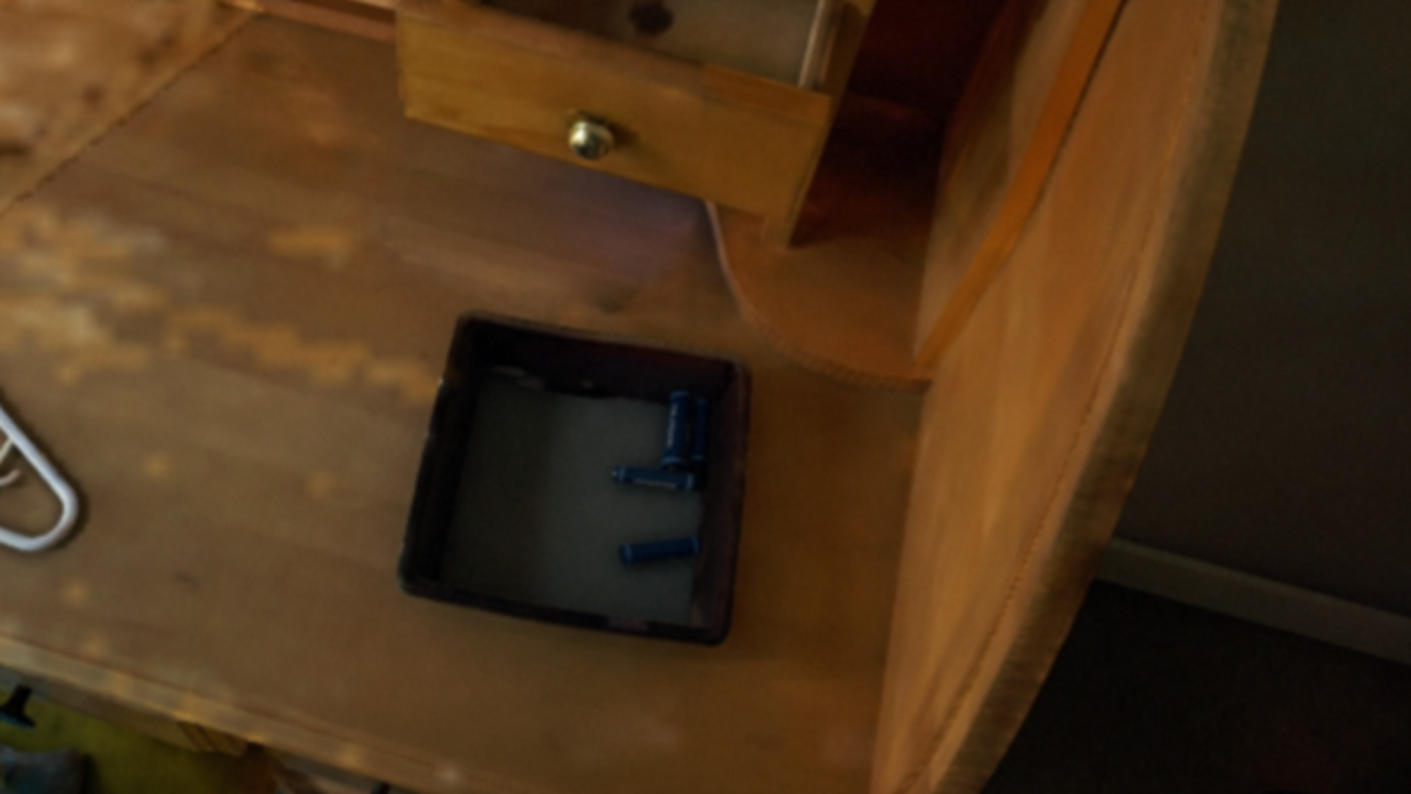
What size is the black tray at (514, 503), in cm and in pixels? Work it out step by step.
Physical size ≈ 17.2 cm
Edges: (421, 452), (742, 504)
Apparent size = √((742 - 421)² + (504 - 452)²) = 325 px
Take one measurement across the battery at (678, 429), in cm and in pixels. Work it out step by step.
Physical size ≈ 4.9 cm
Edges: (673, 471), (684, 390)
Apparent size = √((684 - 673)² + (471 - 390)²) = 82 px
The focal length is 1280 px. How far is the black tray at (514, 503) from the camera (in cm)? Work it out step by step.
Depth = focal length × physical size / apparent size = 1280 × 17.2 / 325 = 67.7 cm
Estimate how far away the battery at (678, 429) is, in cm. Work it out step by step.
Depth = focal length × physical size / apparent size = 1280 × 4.9 / 82 = 76.5 cm
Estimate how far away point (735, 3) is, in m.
0.71
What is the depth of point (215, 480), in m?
0.73
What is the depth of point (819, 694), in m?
0.68
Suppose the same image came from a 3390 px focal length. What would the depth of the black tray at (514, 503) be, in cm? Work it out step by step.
Depth = focal length × physical size / apparent size = 3390 × 17.2 / 325 = 179.4 cm
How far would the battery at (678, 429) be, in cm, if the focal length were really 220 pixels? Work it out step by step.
Depth = focal length × physical size / apparent size = 220 × 4.9 / 82 = 13.1 cm
